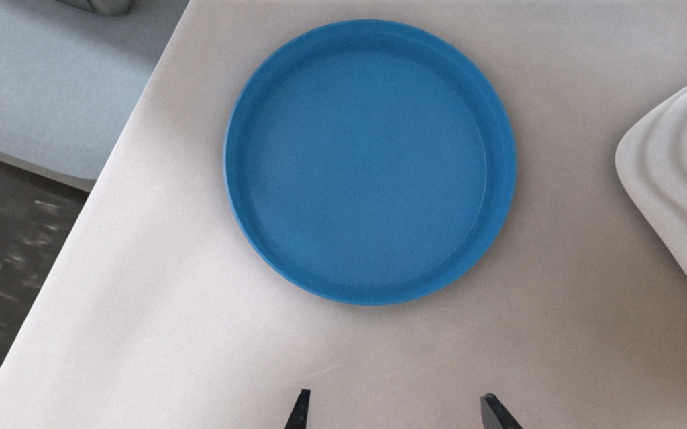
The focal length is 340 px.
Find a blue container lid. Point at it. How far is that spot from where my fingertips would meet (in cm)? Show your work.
Where the fingertips would meet: pixel (394, 393), depth ≈ 10.4 cm
Blue container lid: pixel (380, 112), depth ≈ 17.1 cm
Forward = object depth − fingertip depth = 17.1 − 10.4 = 6.7 cm
Right of the fingertips ≈ 0.3 cm
Down from the fingertips ≈ -10.6 cm
Distance = √(forward² + right² + down²) = √(6.7² + 0.3² + (-10.6)²) = 12.5 cm
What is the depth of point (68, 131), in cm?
36.5
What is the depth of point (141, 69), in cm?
37.1
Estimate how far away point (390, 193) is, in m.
0.166
